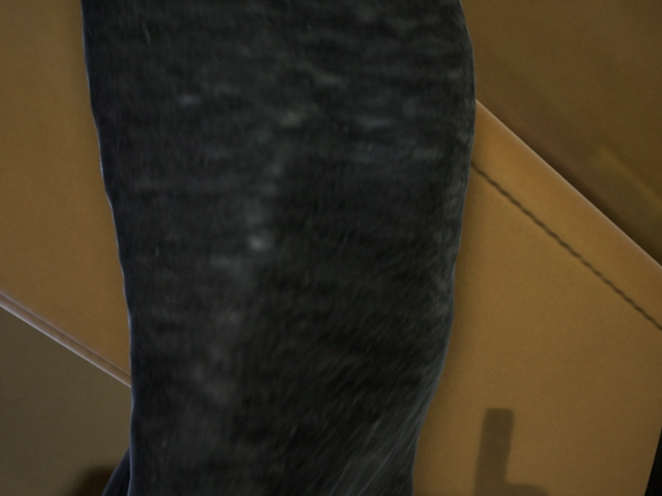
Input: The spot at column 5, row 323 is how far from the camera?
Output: Roughly 29.7cm.
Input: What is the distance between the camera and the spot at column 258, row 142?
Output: Maybe 9.0cm.
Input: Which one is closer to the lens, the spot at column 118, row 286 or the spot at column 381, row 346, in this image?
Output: The spot at column 381, row 346.
